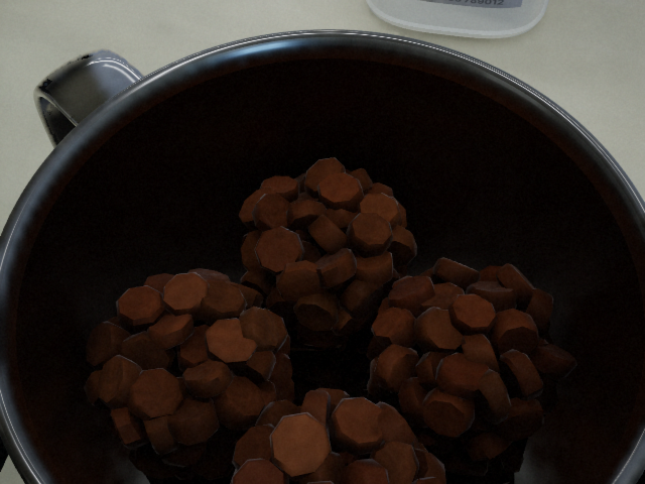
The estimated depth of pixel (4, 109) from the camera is 21 cm.
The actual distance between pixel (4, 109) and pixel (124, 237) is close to 12 cm.
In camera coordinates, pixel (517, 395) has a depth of 10 cm.
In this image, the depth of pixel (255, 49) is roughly 11 cm.
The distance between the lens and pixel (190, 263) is 14 cm.
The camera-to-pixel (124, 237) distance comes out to 12 cm.
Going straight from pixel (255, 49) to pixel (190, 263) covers 5 cm.
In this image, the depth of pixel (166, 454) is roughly 11 cm.
